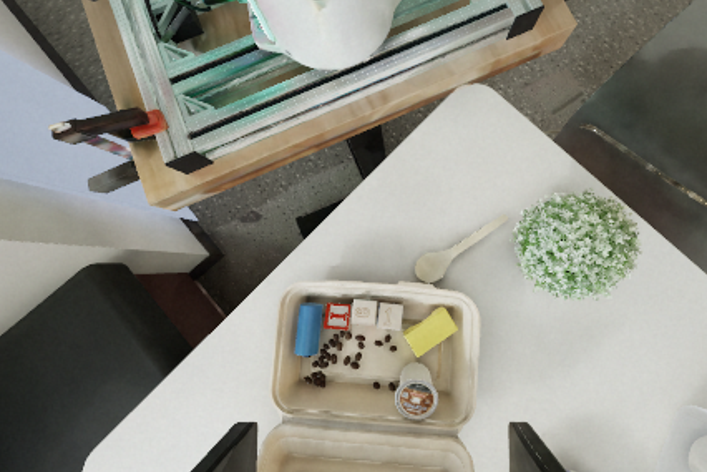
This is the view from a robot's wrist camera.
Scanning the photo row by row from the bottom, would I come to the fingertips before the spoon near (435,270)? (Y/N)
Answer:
Y
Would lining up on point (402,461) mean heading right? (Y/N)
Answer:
Y
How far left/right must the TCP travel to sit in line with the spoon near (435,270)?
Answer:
right 59 mm
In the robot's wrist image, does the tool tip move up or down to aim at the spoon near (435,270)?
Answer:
up
